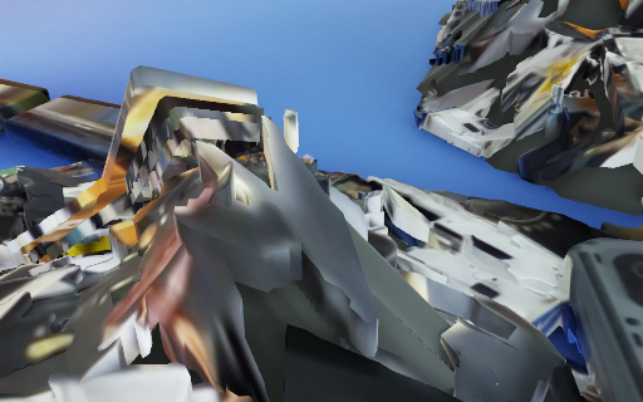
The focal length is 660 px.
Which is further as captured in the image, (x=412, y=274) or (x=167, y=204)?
(x=412, y=274)

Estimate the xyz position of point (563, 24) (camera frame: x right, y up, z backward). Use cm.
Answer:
(10.4, 7.6, -28.4)

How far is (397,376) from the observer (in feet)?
0.30

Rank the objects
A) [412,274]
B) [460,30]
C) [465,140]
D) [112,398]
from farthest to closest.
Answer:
[460,30]
[465,140]
[412,274]
[112,398]

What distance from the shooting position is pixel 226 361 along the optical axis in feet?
0.28

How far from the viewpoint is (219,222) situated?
86 millimetres

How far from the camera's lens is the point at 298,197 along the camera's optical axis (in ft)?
0.30

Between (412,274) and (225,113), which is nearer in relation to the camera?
(225,113)

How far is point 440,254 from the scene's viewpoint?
0.19 meters

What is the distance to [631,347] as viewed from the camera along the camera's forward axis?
15.0cm

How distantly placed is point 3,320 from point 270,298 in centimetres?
4.0

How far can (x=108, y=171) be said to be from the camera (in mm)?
103

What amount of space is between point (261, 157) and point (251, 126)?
0.01 metres

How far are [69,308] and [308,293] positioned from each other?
0.123ft

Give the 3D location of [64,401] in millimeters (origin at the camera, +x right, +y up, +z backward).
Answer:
(-31, -25, -81)

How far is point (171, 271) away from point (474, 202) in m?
0.15

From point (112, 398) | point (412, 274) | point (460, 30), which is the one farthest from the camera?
point (460, 30)

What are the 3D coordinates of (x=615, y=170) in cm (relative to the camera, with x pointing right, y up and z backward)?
(10.3, 1.1, -23.1)

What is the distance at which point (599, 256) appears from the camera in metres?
0.18

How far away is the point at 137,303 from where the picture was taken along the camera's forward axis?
85 millimetres

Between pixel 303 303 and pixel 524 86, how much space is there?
0.21 meters

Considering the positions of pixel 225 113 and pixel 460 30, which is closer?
pixel 225 113
